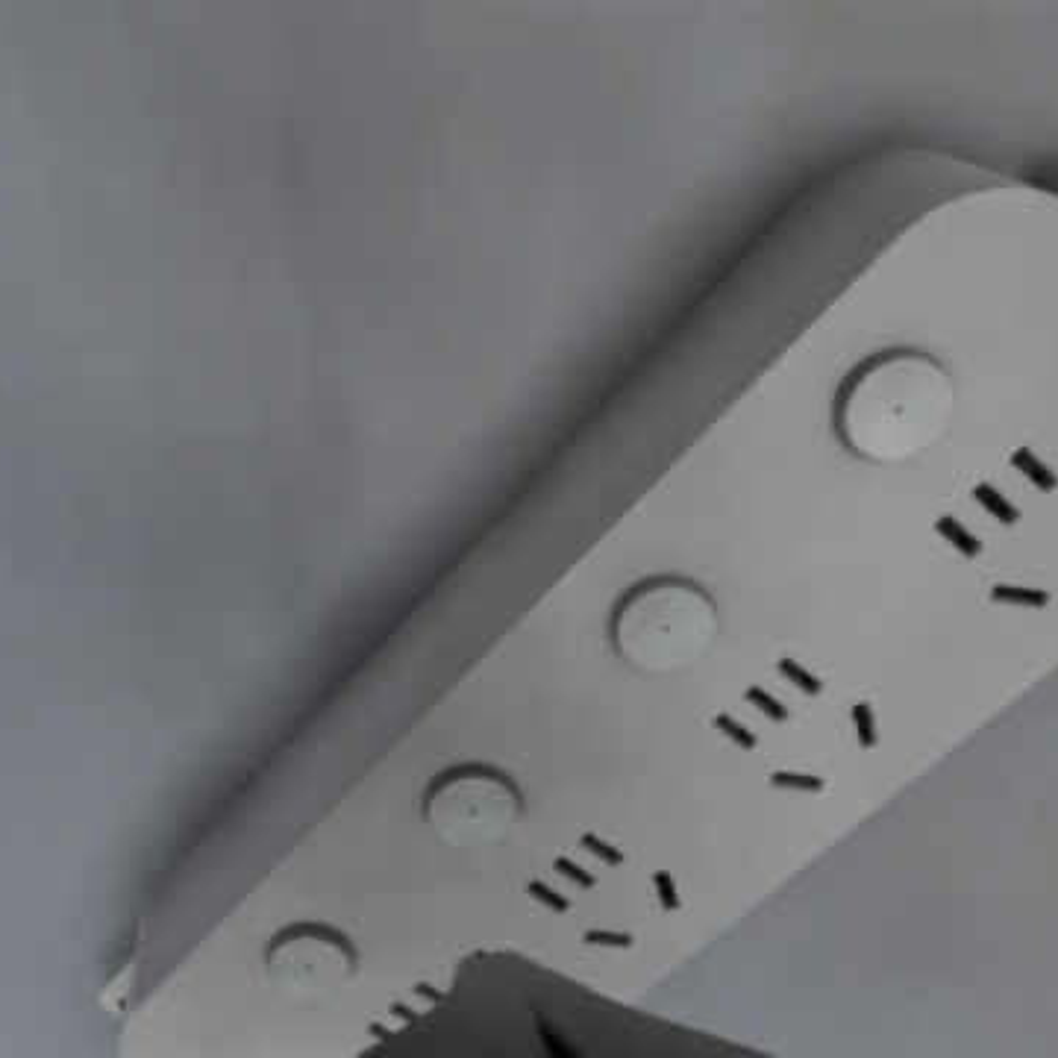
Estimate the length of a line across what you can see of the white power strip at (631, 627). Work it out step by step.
Actual size ~ 7.5 cm
Opposite edges: (524, 493), (816, 858)
Size in pixels = sqrt((816 - 524)**2 + (858 - 493)**2) = 467 px
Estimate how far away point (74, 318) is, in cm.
16.1
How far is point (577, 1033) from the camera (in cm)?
8.2
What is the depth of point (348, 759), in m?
0.17
